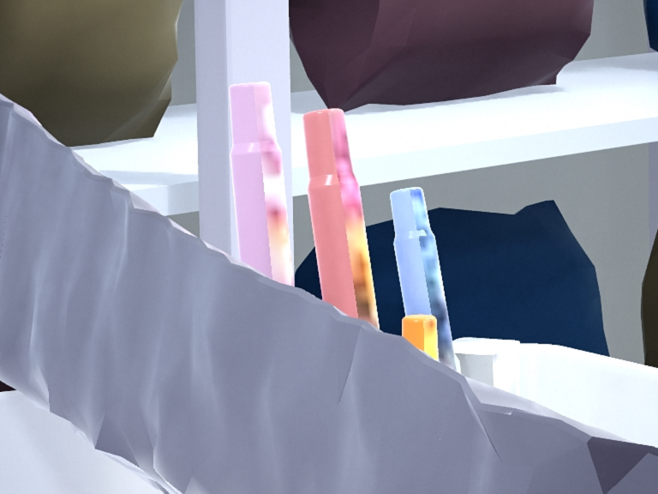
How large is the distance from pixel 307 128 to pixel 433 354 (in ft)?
0.197

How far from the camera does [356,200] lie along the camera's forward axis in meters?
0.765

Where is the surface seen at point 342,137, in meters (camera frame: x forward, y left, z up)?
(0.766, -0.003, 0.025)

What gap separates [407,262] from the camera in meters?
0.795

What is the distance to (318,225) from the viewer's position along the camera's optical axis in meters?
0.765

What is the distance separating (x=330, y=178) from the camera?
0.763 m

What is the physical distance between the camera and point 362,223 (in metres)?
0.766

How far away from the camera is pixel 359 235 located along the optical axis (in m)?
0.764

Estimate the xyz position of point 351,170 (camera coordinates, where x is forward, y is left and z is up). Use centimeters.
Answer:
(76.7, -0.5, 1.8)

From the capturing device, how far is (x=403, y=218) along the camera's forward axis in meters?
0.796

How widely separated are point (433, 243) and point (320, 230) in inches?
1.67

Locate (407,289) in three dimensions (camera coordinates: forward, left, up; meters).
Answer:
(0.795, -0.019, -0.010)

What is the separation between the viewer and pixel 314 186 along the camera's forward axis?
76.5 centimetres

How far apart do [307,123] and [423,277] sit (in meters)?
0.052

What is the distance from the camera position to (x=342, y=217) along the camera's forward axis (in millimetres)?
762

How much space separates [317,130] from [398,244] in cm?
4.5
